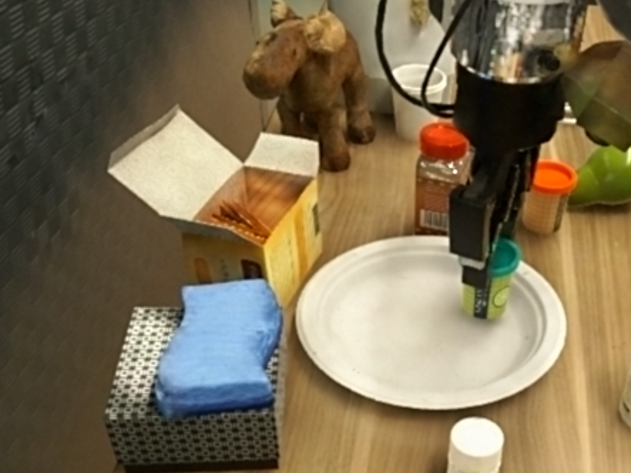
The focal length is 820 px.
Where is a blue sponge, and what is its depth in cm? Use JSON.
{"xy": [232, 376], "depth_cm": 50.6}
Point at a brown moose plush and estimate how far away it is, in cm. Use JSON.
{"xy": [311, 50], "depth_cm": 74.8}
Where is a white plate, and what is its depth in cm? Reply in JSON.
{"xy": [373, 341], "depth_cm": 66.3}
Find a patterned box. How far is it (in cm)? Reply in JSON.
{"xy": [138, 358], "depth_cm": 55.2}
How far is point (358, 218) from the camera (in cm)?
79.8
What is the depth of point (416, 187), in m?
0.733
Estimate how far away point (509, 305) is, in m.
0.707
